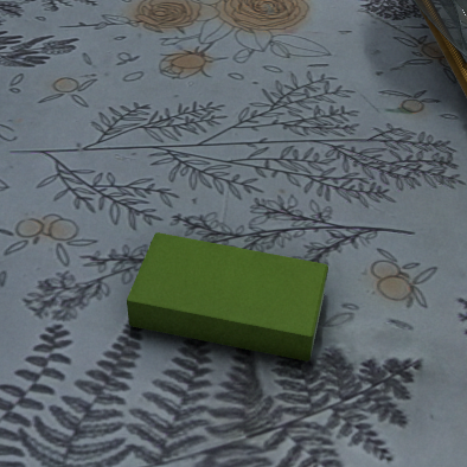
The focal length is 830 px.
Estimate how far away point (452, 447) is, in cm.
21.8
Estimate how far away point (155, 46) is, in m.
0.337
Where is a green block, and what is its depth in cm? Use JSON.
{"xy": [277, 325], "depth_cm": 22.6}
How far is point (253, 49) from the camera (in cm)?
34.0
